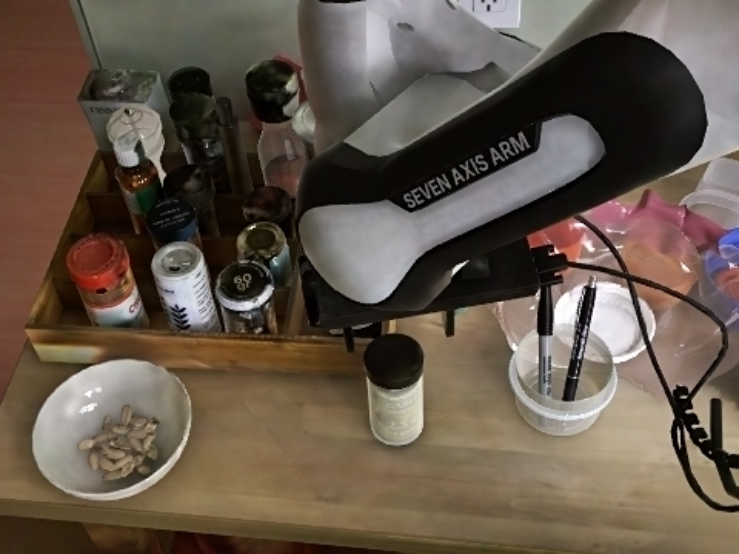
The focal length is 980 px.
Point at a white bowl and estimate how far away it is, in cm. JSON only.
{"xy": [65, 430], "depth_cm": 91.7}
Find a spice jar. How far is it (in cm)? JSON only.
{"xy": [402, 407], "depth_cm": 85.5}
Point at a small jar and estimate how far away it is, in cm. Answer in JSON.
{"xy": [268, 327], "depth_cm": 94.8}
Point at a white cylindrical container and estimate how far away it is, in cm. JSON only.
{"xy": [173, 262], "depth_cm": 91.8}
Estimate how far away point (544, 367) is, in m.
0.88
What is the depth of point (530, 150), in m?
0.39
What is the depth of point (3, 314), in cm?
223.6
